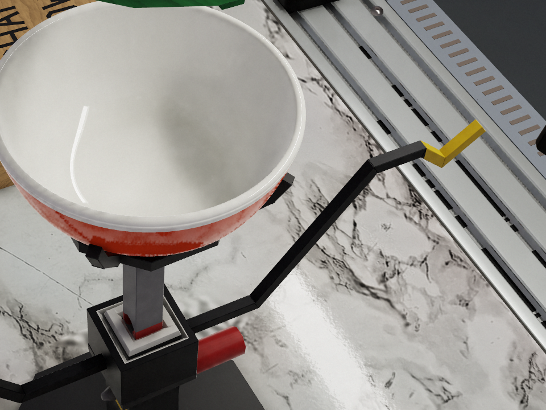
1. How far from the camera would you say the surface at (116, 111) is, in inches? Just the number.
19.4
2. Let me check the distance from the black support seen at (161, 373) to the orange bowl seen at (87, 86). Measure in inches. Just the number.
6.0
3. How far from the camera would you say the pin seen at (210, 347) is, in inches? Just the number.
23.9
